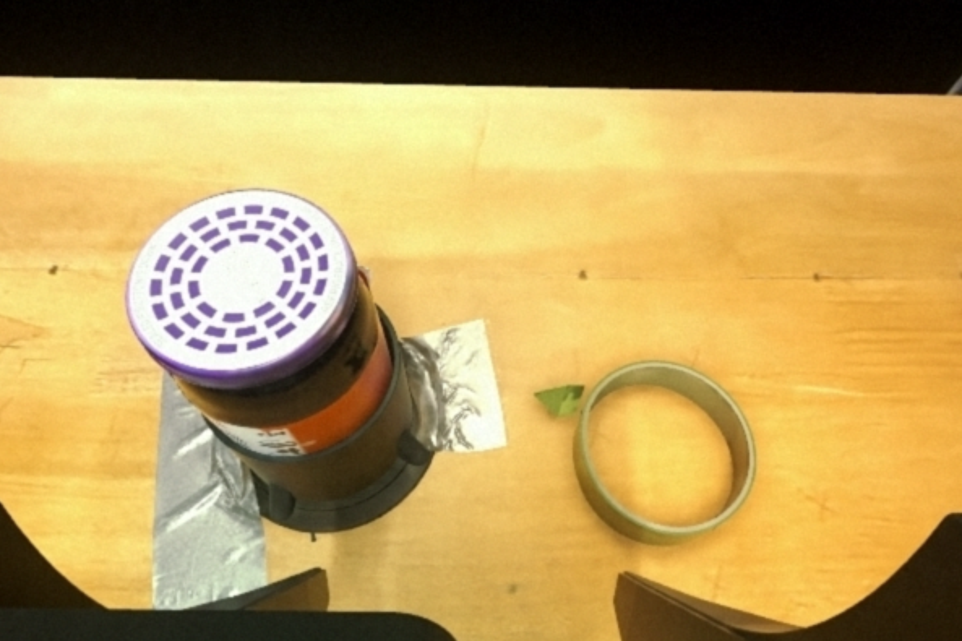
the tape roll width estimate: 8.4 cm
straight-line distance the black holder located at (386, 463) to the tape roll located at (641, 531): 11.6 cm
